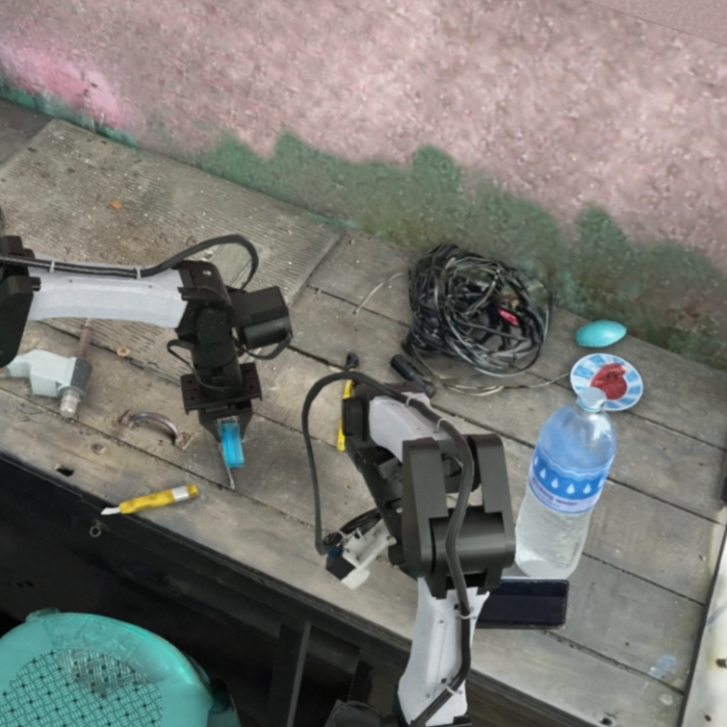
[request] What's the distance from my viewpoint to pixel (488, 278)?
[reply] 1.75 m
[request] Can you measure the clear water bottle near (588, 450) to pixel (495, 604)?
[reply] 0.22 m
[request] If you measured from the camera, how much farther would pixel (144, 367) be than pixel (495, 604)?
[reply] 0.27 m
[request] camera to the clear water bottle near (588, 450) distance pls
[reply] 1.25 m
